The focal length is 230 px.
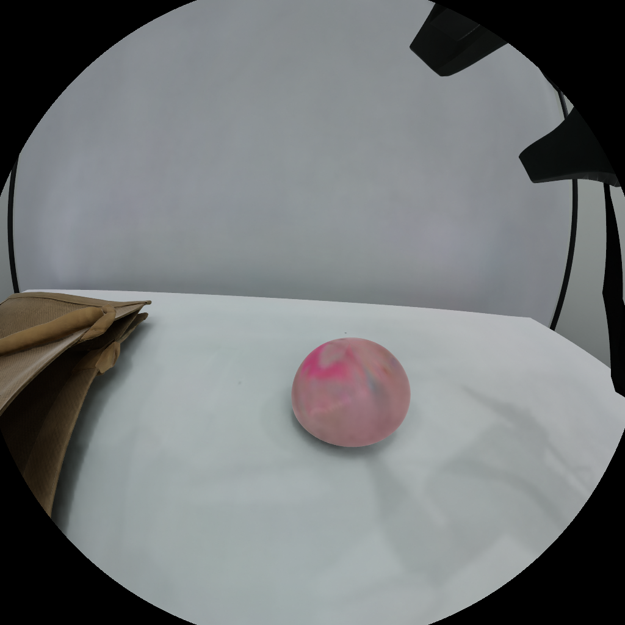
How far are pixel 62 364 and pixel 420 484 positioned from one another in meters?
0.259

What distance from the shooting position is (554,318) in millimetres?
578

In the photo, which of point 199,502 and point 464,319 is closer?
point 199,502

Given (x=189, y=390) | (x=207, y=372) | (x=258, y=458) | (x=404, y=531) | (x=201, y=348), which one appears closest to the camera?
(x=404, y=531)

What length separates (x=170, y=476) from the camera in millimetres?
75

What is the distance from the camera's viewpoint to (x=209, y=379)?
0.152 metres

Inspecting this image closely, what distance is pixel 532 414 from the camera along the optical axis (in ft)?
0.380

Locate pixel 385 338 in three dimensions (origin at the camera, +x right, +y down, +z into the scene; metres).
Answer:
(0.080, 0.028, 0.243)

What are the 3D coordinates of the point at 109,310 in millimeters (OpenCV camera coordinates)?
(-147, -1, 121)

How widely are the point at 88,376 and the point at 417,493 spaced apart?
0.651 feet

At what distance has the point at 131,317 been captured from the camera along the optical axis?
0.560 feet

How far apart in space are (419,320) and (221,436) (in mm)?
291

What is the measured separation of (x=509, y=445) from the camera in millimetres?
94

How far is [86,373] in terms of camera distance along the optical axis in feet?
0.308

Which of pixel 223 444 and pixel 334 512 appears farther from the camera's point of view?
pixel 223 444

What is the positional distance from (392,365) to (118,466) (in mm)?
153

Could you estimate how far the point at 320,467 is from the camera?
96 mm
